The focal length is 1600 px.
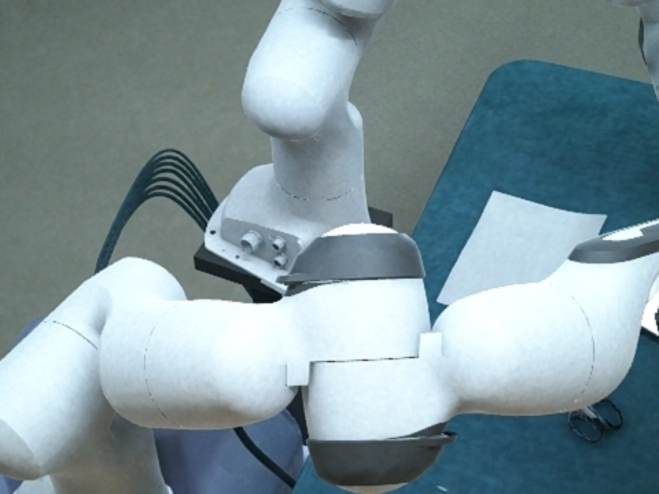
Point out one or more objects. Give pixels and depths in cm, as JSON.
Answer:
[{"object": "scissors", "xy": [604, 423], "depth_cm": 186.5}]

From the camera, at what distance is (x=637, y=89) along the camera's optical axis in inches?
89.04

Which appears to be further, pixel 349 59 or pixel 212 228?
pixel 212 228

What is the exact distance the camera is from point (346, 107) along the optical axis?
179.6 cm

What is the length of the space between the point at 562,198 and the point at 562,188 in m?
0.02

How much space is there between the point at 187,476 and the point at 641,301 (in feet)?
2.53

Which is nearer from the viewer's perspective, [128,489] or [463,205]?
[128,489]

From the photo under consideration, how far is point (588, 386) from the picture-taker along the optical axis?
4.306 ft

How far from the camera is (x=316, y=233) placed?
1.95 meters

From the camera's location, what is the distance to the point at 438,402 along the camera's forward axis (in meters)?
1.28

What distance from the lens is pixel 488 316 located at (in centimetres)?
126.1

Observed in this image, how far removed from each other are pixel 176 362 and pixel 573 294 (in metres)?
0.33

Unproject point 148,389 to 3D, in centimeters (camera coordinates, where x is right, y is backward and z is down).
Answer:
(-15.0, -132.5, 11.8)

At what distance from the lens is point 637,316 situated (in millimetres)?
1358

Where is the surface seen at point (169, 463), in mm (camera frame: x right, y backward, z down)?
(-191, -1909, 258)

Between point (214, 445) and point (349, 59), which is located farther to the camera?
point (214, 445)

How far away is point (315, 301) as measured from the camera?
1.28 meters

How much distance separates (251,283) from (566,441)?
0.45m
